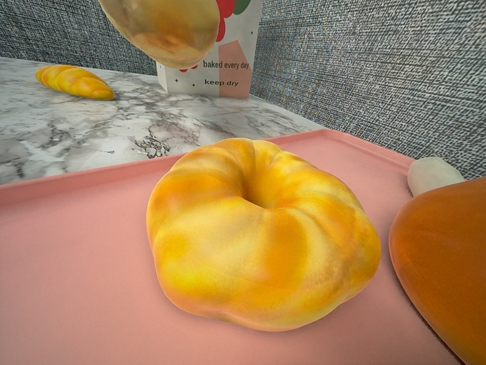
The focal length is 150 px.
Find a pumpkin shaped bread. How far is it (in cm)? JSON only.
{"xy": [237, 257], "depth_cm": 3.8}
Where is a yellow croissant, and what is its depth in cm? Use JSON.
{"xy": [84, 88], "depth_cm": 20.9}
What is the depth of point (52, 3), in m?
0.373
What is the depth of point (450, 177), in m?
0.112
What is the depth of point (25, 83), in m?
0.225
